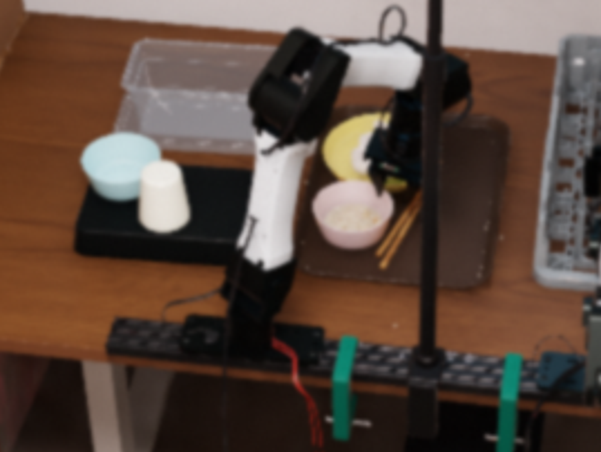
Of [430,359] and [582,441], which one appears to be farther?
[582,441]

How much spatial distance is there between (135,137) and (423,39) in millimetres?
582

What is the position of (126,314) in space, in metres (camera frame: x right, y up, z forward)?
(-0.252, -0.128, 2.840)

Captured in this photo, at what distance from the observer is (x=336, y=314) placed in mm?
2830

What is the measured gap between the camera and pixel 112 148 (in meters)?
3.01

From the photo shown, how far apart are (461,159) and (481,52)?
292 millimetres

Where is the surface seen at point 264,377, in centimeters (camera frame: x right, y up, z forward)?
(-5.0, -21.2, 276.4)

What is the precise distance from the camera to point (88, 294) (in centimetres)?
287.4

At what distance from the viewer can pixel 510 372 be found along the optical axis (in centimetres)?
268.4

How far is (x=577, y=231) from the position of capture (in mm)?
2859

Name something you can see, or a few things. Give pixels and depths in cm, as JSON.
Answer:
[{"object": "pale pink bowl", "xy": [338, 191], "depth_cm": 297.5}, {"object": "blue bowl", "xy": [101, 164], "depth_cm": 301.0}]

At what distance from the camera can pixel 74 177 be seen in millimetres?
3077

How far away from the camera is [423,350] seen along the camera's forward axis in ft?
8.80

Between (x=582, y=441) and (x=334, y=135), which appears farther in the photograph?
(x=582, y=441)

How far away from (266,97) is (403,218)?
49.7cm

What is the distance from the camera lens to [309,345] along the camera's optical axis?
2.74 m

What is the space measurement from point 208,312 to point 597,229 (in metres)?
0.60
